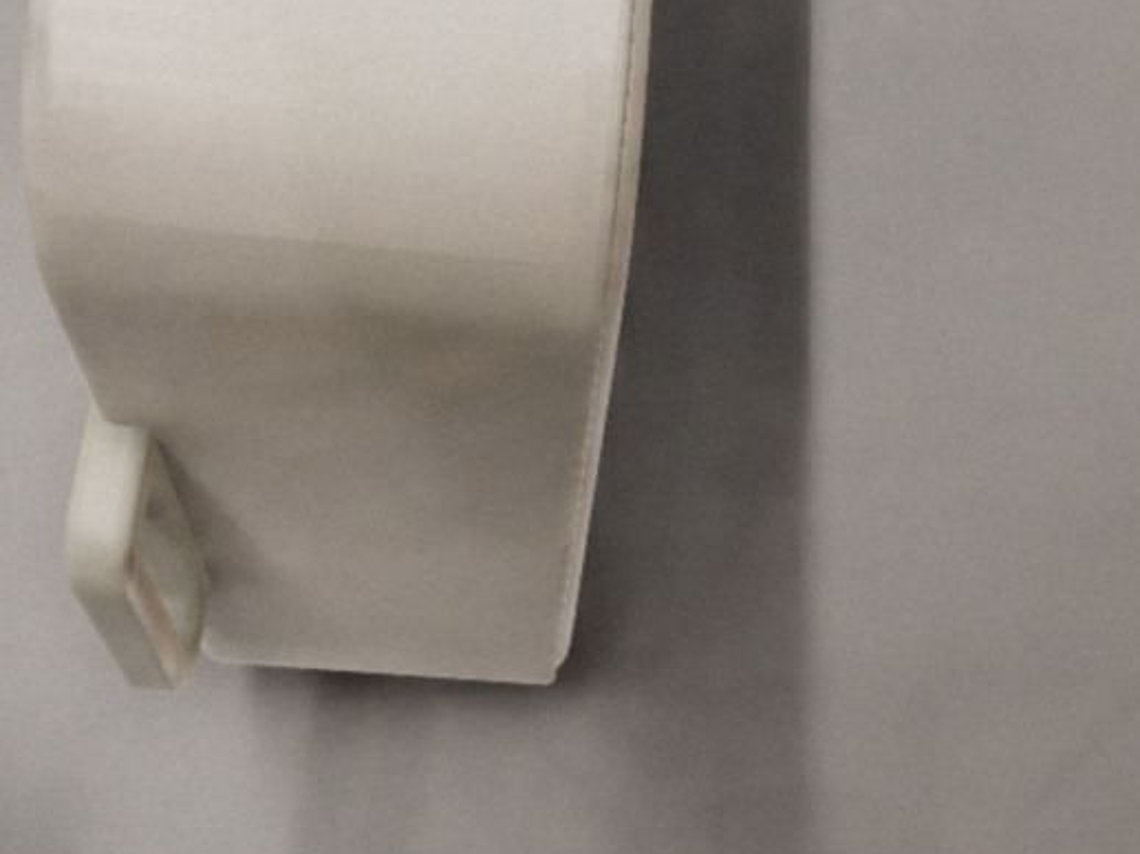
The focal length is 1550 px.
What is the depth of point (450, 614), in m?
0.107
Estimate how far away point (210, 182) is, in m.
0.069
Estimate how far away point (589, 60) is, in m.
0.070
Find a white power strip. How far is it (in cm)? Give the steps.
Pixel: (331, 263)
Edge pixels: (60, 326), (619, 326)
Span in pixels = 619 − 60 = 559 px
True span ≈ 2.7 cm
Depth = focal length × true span ÷ span in pixels = 1550 × 2.7 ÷ 559 = 7.5 cm
